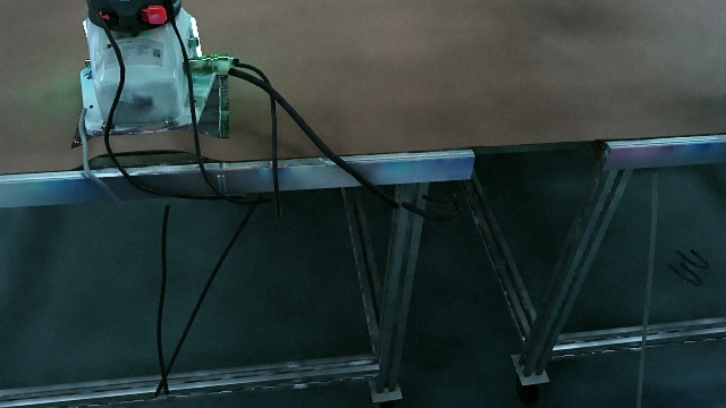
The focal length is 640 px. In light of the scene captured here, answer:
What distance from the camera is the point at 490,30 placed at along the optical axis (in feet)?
3.639

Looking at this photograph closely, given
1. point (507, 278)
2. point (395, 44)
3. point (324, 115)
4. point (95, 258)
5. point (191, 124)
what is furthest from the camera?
point (95, 258)

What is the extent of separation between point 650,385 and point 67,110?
1.334 metres

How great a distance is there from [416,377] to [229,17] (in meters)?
0.871

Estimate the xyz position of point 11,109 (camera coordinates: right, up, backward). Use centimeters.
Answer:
(-47.9, 12.9, -87.3)

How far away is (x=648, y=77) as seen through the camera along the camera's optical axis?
40.17 inches

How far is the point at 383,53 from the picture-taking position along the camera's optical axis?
3.385 feet

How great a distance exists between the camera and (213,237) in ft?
5.686

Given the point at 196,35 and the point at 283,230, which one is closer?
the point at 196,35

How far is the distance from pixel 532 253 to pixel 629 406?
472 millimetres

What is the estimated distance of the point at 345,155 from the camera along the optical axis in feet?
2.764

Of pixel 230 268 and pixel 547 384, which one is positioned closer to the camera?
pixel 547 384

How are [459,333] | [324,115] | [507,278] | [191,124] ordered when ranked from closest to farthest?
[191,124] → [324,115] → [507,278] → [459,333]

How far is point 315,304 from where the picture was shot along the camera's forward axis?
5.204ft

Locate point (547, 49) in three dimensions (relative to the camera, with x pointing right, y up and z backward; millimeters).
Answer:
(309, 259, -1070)

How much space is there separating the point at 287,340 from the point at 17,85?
2.725ft

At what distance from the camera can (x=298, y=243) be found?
1.734m

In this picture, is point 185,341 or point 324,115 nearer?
point 324,115

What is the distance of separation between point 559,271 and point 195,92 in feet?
2.330

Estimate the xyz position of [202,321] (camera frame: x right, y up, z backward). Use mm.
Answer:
(-385, -281, -1532)

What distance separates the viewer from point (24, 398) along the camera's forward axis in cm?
118.4

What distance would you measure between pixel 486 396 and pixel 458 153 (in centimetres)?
76.9

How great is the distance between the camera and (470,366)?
1478 millimetres
